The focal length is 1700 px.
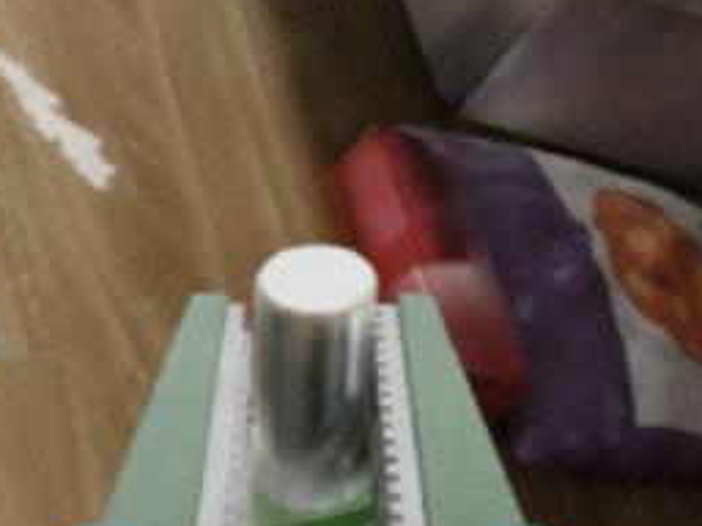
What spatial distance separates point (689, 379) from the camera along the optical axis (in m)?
0.526

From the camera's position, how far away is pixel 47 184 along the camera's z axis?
453 mm

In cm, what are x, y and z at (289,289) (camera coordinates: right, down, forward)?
(-0.8, 0.3, 20.7)

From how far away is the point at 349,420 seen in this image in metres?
0.215

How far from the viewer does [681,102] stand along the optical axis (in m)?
0.618

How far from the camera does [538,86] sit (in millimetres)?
590

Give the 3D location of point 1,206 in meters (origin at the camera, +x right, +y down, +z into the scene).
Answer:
(-0.090, -0.015, 0.437)

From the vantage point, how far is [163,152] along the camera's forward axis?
490 mm

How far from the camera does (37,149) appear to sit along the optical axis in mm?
459

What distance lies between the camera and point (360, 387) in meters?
0.213

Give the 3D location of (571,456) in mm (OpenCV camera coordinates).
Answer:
(65, 57, 498)

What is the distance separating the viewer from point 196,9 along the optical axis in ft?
1.792
